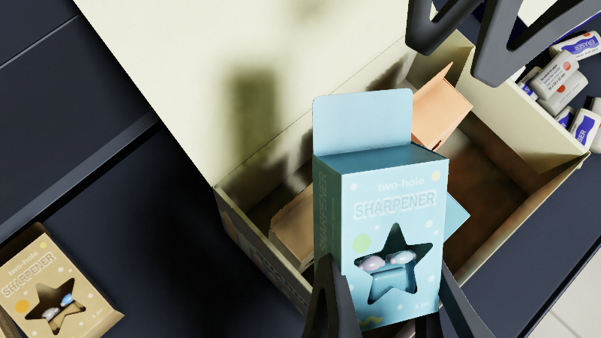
If I'm looking through this camera, how far away is the blue small box seen at column 359, row 216? I need it in cm. Format: JSON
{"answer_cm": 23.7}

Which is further into the scene, the spot at column 575, row 211 or the brown small box seen at column 64, row 332? Format: JSON
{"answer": "spot at column 575, row 211"}

Can you tell me which is farther away, the spot at column 592, row 56 or the spot at column 320, row 142? Format: JSON
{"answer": "spot at column 592, row 56"}

Quick one: depth of the spot at column 370, row 195? I need it in cm. Format: JSON
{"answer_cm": 23.5}

Quick check: how far is the brown small box seen at column 64, row 332 from the blue small box seen at column 359, row 216? I need it in cm. Format: JSON
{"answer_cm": 25.9}

Is the spot at column 14, row 324 further away from the camera than the spot at column 259, row 91? Format: JSON
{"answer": true}

The spot at column 338, row 169 — depth? I need it in cm. Format: JSON
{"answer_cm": 23.6}

